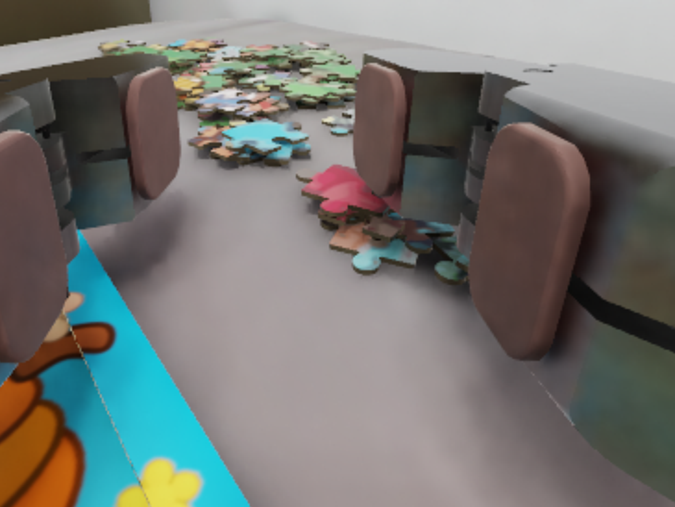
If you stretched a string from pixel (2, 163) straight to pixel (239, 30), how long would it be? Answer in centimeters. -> ~39.8 centimetres
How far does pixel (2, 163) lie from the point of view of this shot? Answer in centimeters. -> ~5.6 centimetres
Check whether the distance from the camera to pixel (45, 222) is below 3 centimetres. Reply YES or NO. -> NO
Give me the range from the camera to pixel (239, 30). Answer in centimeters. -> ~40.8 centimetres
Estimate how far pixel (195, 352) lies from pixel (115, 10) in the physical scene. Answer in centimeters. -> ~56.5 centimetres
